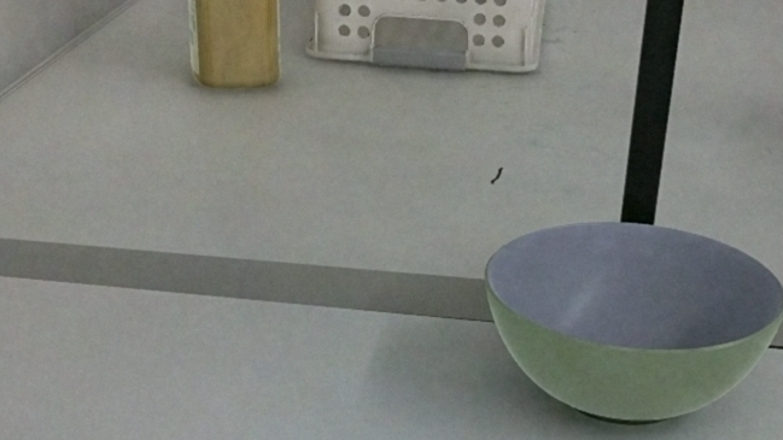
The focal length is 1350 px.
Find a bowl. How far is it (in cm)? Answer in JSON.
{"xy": [643, 320], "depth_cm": 64.1}
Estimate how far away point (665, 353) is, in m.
0.528
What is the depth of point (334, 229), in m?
0.759
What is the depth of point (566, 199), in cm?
82.3
